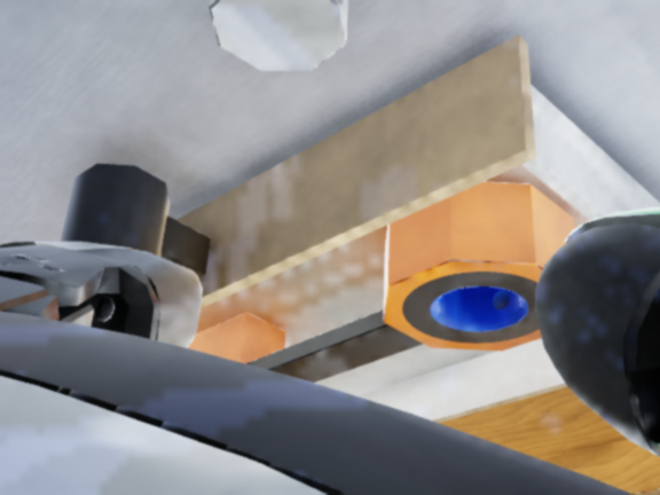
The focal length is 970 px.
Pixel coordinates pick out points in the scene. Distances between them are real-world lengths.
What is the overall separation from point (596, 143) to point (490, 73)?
0.047 meters

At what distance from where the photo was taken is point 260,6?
0.130 metres

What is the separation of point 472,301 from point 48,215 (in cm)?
11.2

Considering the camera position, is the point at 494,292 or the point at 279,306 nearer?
the point at 494,292

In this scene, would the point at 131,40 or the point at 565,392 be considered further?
the point at 565,392

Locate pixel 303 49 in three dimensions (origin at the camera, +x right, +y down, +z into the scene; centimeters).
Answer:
(-0.4, -2.8, 13.7)

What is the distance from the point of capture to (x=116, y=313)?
0.433ft

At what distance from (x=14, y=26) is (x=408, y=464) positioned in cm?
18.2

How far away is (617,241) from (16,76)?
0.456 ft

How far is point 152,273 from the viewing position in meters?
0.125

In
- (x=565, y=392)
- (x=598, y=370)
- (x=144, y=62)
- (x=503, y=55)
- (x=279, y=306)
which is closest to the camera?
(x=598, y=370)

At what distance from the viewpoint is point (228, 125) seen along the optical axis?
21.8 cm

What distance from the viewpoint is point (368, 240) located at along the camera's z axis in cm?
24.2

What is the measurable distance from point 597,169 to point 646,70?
0.90 inches

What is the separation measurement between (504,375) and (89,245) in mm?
180

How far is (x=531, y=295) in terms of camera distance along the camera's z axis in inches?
8.58

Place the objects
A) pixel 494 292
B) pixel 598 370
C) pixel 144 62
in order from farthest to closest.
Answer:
pixel 494 292 > pixel 144 62 > pixel 598 370

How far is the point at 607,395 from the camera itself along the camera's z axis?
0.118 metres

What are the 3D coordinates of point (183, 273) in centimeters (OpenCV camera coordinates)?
(-2.0, 0.4, 13.6)

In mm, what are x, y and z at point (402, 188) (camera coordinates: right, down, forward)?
(14, -11, 186)

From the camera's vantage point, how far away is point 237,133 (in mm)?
221

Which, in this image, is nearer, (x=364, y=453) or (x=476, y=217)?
(x=364, y=453)

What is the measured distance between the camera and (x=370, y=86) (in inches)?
8.05
